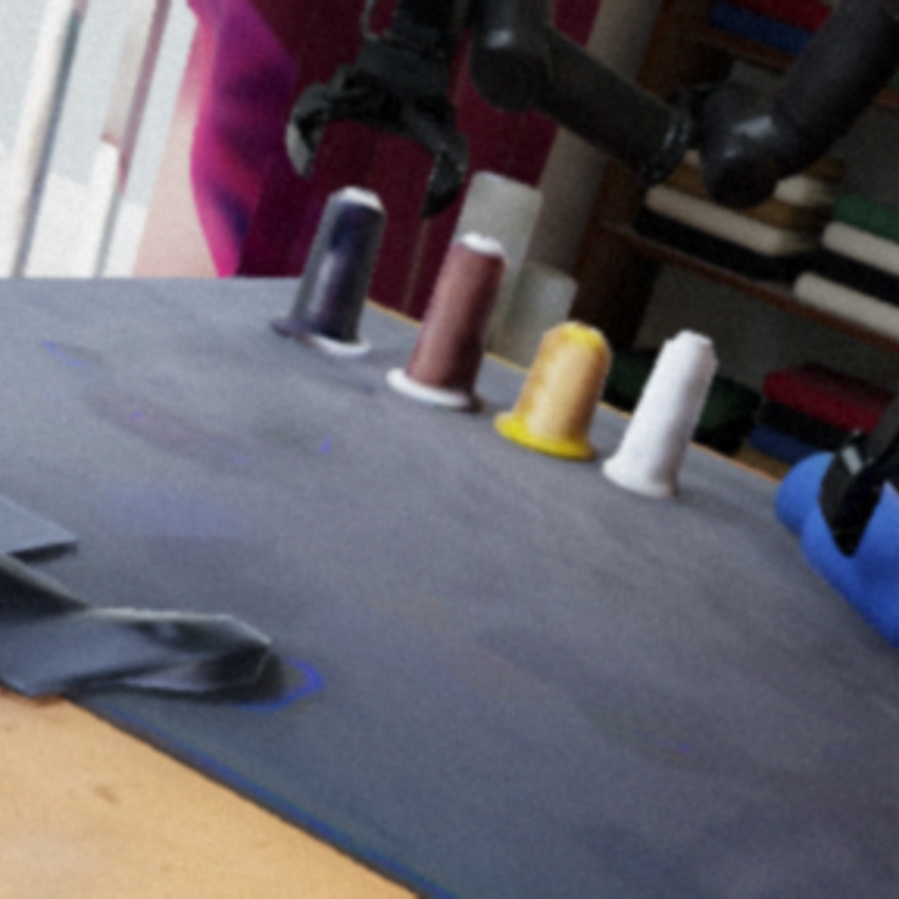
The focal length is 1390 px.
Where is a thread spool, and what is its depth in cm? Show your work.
Pixel: (682, 394)
Endpoints: (636, 491), (711, 342)
Apparent size = √((711 − 636)² + (491 − 342)²) = 167 px
Real size ≈ 11.9 cm
Distance = focal length × real size ÷ apparent size = 1390 × 11.9 ÷ 167 = 99.0 cm
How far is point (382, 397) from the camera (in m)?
1.003
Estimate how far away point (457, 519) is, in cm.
81.4
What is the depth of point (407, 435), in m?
0.938
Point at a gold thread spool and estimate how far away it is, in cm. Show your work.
Pixel: (550, 404)
Endpoints: (543, 455), (560, 325)
Apparent size = √((560 − 543)² + (455 − 325)²) = 131 px
Real size ≈ 9.5 cm
Distance = focal length × real size ÷ apparent size = 1390 × 9.5 ÷ 131 = 100.8 cm
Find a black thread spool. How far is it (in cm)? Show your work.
Pixel: (354, 220)
Endpoints: (318, 349), (336, 193)
Apparent size = √((336 − 318)² + (349 − 193)²) = 157 px
Real size ≈ 11.9 cm
Distance = focal length × real size ÷ apparent size = 1390 × 11.9 ÷ 157 = 105.4 cm
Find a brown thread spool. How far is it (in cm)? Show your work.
Pixel: (447, 326)
Endpoints: (428, 405), (503, 253)
Apparent size = √((503 − 428)² + (405 − 253)²) = 169 px
Real size ≈ 12.5 cm
Distance = focal length × real size ÷ apparent size = 1390 × 12.5 ÷ 169 = 102.8 cm
